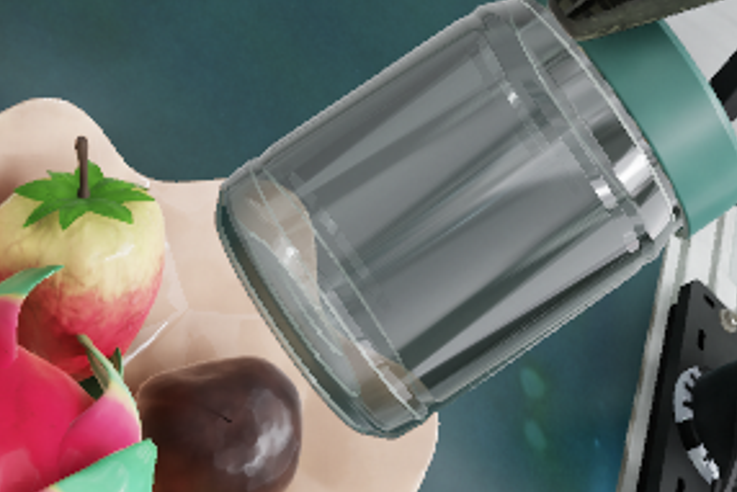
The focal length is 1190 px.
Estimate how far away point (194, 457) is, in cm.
37.9
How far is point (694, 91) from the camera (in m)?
0.254
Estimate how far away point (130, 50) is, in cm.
52.2
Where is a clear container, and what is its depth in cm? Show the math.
Position in the image: (545, 209)
Opposite edges: (273, 336), (616, 98)
Size in pixels = sqrt((616 - 273)**2 + (336 - 98)**2) = 417 px
Physical size ~ 8.8 cm
Depth = focal length * physical size / size in pixels = 1190 * 8.8 / 417 = 25.1 cm
